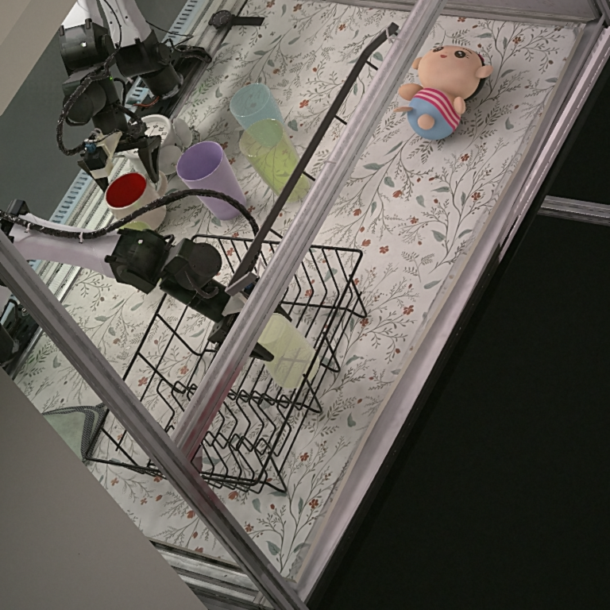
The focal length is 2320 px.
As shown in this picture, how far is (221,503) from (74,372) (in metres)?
0.756

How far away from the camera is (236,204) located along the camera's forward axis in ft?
11.733

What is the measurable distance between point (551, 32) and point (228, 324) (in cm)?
83.6

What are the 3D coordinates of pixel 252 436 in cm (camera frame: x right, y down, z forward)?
(-8.4, 21.0, 370.1)

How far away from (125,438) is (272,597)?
19.35 inches

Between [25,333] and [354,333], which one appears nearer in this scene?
[354,333]

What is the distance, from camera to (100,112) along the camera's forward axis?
13.116ft

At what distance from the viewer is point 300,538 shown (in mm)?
3538

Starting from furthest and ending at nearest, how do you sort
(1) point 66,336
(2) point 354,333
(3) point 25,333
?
1. (3) point 25,333
2. (2) point 354,333
3. (1) point 66,336

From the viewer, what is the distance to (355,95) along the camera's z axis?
408.1 cm

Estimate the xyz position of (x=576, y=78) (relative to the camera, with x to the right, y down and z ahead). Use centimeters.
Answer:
(45.8, -38.3, 392.0)

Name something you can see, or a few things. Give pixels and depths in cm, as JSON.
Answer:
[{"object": "tall green clear cup", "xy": [260, 140], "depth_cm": 395.1}, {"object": "black dish rack", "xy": [351, 279], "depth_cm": 365.6}, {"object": "doll", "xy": [431, 120], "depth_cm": 387.5}, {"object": "black wristwatch", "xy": [221, 16], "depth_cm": 434.0}]

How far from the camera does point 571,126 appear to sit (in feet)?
12.778

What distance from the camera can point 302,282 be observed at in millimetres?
3860

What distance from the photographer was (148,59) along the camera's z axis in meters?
4.159

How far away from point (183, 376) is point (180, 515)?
0.907 feet

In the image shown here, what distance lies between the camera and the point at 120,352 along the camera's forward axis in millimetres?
3932

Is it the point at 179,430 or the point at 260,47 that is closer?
the point at 179,430
